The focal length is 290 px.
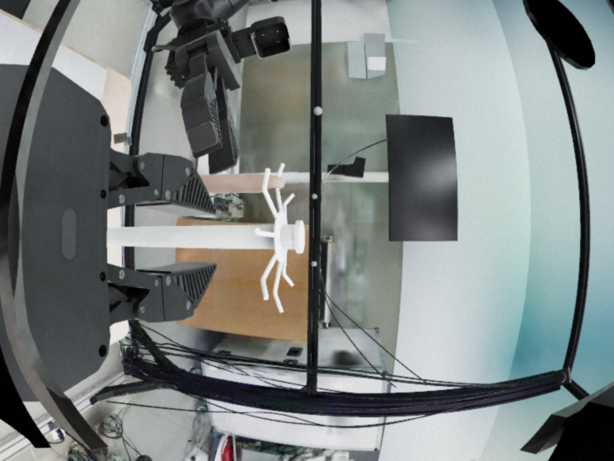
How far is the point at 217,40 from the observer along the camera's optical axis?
256 millimetres

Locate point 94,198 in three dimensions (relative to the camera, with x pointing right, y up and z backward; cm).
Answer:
(-6.1, 0.9, -6.5)

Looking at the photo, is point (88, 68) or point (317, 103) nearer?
point (88, 68)

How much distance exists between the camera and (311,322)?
1.069 m

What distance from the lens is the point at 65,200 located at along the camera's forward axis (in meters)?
0.054

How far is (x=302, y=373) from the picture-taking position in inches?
67.41

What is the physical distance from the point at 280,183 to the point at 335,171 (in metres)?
1.678

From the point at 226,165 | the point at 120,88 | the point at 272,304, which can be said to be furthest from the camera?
the point at 272,304

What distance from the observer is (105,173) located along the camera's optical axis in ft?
0.230

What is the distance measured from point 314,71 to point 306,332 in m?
1.503

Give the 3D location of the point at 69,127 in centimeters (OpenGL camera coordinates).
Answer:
(-6.1, 2.7, -5.3)

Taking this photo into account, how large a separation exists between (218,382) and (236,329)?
599mm

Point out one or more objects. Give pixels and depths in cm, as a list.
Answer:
- white utensil stand (199,238): 21.7 cm

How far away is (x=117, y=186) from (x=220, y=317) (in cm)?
179.7

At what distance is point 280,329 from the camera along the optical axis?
5.791 feet

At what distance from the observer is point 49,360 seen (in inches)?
1.70

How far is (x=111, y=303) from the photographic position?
9.5cm
